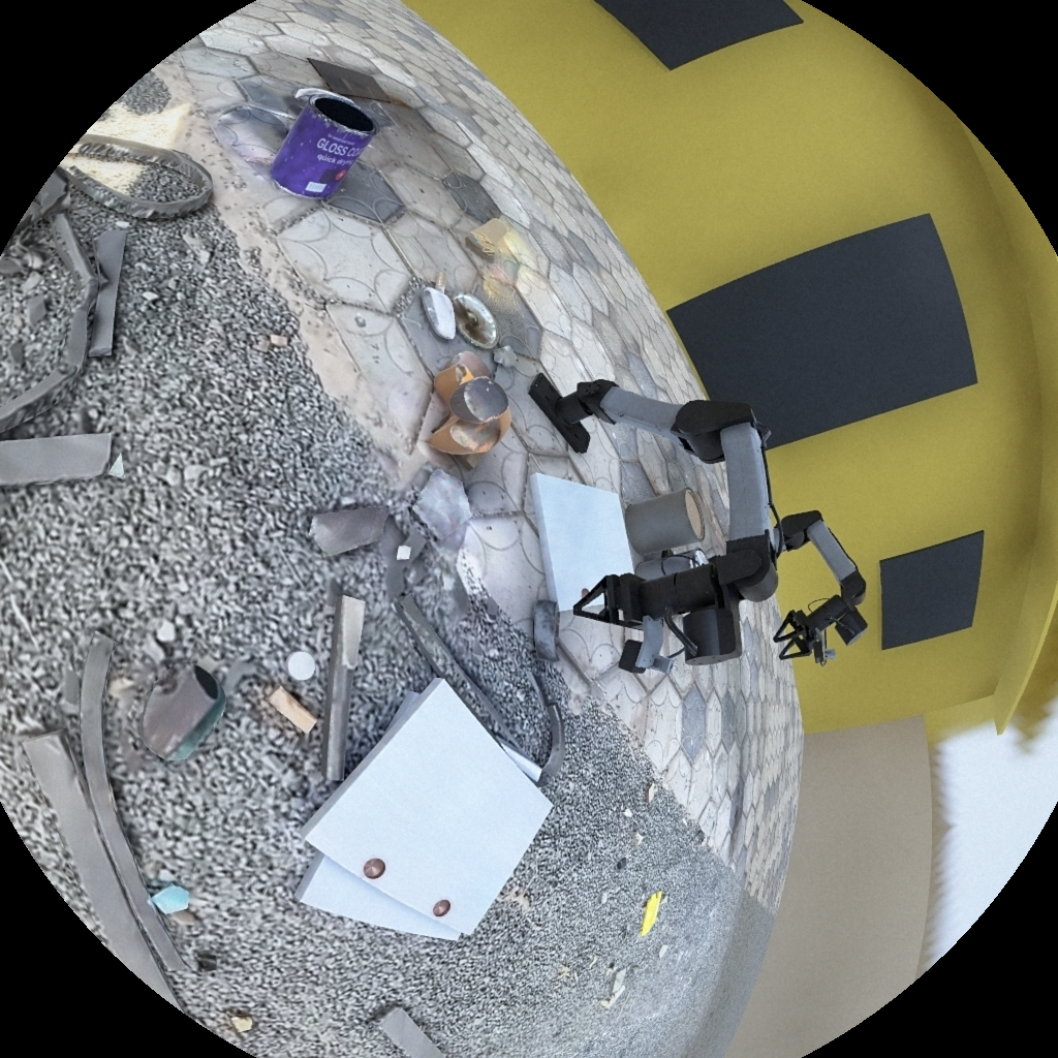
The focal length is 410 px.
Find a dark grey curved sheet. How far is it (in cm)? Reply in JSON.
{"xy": [545, 612], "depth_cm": 68.1}
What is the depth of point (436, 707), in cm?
44.5
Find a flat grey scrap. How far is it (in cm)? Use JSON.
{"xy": [343, 532], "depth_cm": 44.4}
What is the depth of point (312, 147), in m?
0.373
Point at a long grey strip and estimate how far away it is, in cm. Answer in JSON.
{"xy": [94, 660], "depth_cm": 19.7}
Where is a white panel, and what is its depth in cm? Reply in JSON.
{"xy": [429, 807], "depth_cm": 39.6}
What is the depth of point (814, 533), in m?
0.901
